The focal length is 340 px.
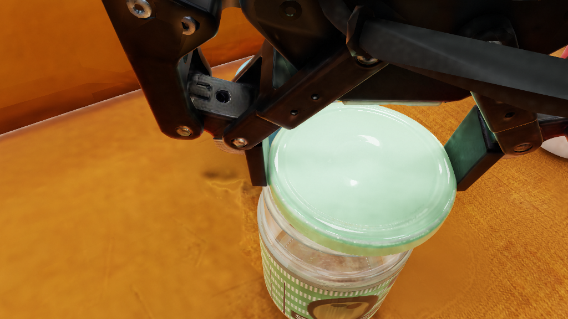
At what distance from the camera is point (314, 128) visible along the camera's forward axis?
0.555ft

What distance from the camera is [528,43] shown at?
8.0 cm

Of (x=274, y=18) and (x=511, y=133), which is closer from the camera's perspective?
(x=274, y=18)

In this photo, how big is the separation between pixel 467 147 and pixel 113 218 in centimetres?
26.0

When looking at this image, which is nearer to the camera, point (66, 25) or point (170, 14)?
point (170, 14)

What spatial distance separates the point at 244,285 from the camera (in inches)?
9.44

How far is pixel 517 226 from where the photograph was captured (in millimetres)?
271

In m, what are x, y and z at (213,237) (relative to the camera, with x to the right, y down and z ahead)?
(-0.055, 0.061, 0.265)

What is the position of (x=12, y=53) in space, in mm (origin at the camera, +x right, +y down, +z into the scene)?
(-263, -102, 329)

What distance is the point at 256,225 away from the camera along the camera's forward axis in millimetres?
272

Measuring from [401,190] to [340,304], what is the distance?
0.07 m

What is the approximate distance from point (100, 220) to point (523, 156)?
0.38m

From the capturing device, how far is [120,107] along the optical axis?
1.254 feet

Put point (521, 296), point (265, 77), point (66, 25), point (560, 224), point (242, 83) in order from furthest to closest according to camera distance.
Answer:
point (66, 25), point (560, 224), point (521, 296), point (242, 83), point (265, 77)

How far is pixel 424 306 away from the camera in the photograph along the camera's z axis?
231 mm

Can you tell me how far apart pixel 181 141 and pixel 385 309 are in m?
0.23

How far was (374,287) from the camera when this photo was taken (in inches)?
6.44
